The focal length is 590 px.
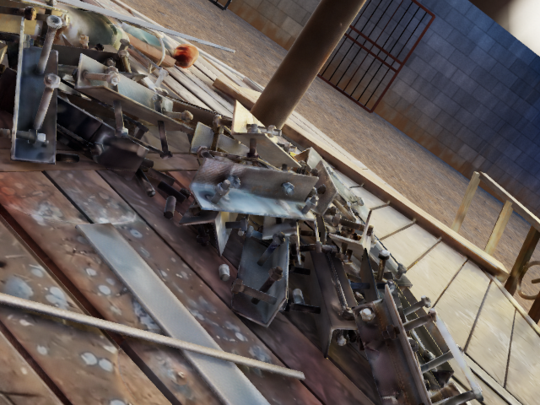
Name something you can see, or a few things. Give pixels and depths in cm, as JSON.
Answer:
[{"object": "loose steel bracket", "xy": [209, 190], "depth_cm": 63.7}, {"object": "long thin cream rod", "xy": [27, 303], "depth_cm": 40.8}, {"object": "flat steel strip", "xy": [163, 315], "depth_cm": 49.0}]

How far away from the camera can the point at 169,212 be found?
0.640 meters

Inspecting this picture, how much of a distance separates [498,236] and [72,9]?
1.107 metres

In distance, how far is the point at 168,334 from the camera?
0.475 meters

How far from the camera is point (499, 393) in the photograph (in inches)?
31.52

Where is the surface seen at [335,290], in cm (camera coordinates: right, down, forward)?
(7.1, 9.6, 64.1)

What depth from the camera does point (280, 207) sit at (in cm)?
68.8

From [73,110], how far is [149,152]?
0.148 metres

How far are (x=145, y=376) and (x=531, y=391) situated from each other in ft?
2.242

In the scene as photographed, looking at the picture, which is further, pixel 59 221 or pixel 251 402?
pixel 59 221

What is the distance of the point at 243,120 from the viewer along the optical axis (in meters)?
0.679

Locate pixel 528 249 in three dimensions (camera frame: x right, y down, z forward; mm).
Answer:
(601, 109, 1358)

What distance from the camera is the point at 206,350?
1.571ft

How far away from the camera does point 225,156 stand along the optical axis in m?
0.701

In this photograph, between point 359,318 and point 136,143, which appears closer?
point 359,318

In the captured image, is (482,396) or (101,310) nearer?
(101,310)

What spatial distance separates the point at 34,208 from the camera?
0.514 metres

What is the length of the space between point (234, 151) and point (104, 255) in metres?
0.314
